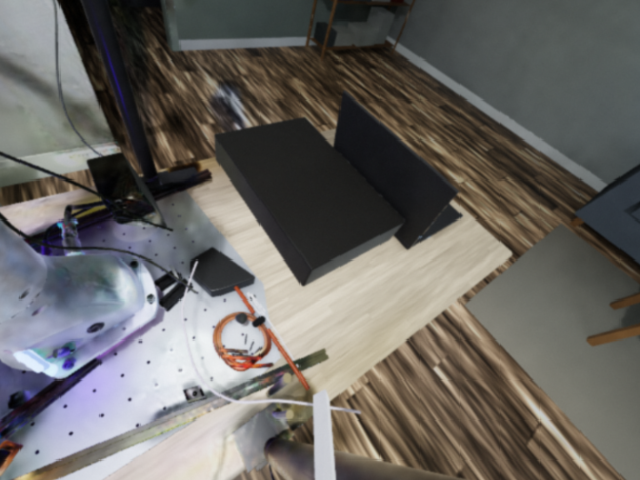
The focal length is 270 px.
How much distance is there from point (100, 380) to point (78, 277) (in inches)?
7.17

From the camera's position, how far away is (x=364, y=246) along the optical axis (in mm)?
656

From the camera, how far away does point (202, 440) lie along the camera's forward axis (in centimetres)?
41.7

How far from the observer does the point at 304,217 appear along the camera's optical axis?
24.27 inches

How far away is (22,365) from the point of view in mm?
346

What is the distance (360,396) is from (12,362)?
46.12 inches

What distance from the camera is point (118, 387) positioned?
1.352 ft

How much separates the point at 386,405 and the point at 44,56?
209.8 cm

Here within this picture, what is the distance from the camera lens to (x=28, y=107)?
1.133 meters

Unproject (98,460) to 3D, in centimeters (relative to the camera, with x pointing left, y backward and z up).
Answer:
(30.4, -34.9, -30.2)

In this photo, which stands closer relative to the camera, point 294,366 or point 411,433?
point 294,366

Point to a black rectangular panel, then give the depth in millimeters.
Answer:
(384, 148), 640 millimeters

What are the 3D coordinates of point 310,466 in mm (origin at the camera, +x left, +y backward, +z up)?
(7, -185, -154)

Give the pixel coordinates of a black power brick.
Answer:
(224, 272)

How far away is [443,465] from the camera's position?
3.779ft

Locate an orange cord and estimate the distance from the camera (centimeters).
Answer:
(233, 364), 46.1 centimeters

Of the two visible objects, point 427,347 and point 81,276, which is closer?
point 81,276

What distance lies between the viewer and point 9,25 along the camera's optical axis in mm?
934

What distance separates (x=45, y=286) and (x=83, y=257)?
8.8 centimetres
